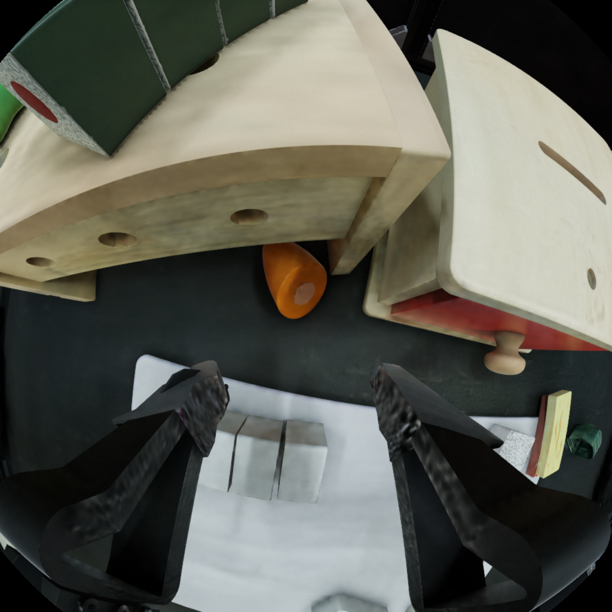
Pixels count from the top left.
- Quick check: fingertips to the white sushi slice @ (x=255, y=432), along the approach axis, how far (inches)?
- To be level with the white sushi slice @ (x=255, y=432), the gripper must still advance 0.6in.
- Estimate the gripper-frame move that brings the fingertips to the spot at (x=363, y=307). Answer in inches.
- The fingertips will meet the spot at (x=363, y=307) after a gripper-frame move of 1.5in to the right, 0.6in down and 3.1in forward.
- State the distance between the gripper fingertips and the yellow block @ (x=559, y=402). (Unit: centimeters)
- From the end effector fingertips to the yellow block @ (x=559, y=402) it is 21.8cm.
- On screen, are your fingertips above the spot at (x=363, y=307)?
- No.
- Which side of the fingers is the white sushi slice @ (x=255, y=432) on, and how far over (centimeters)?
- Relative to the jaws, the side-to-side position of the white sushi slice @ (x=255, y=432) is 2.3cm to the left.
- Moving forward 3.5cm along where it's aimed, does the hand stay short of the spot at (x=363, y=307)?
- Yes.
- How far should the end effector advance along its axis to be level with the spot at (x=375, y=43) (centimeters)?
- Counting only the direction the gripper points, the spot at (x=375, y=43) is ahead of the jaw tips by 0.7cm.
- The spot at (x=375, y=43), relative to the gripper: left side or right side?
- Relative to the end effector, the spot at (x=375, y=43) falls on the right.
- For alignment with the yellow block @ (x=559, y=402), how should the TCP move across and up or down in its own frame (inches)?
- To line the gripper up with the yellow block @ (x=559, y=402) in its own frame, it should move 8.1in to the right and 2.8in down.
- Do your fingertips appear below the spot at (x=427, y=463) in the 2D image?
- No.
